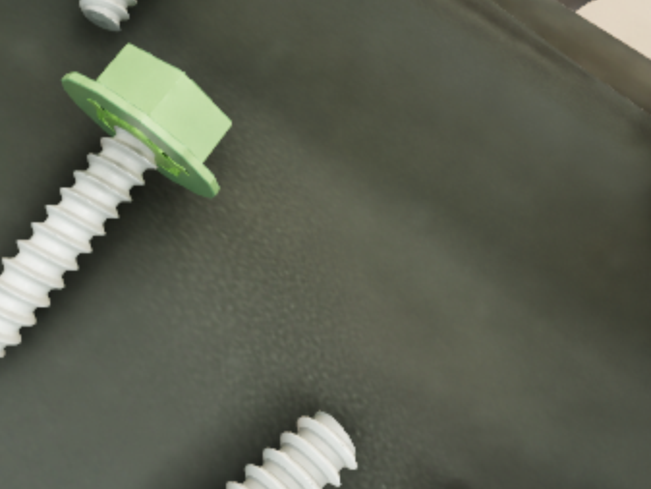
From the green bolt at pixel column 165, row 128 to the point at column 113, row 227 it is 3.1 cm.
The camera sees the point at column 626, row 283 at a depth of 16.9 cm.
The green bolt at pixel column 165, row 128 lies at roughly 11.4 cm from the camera.
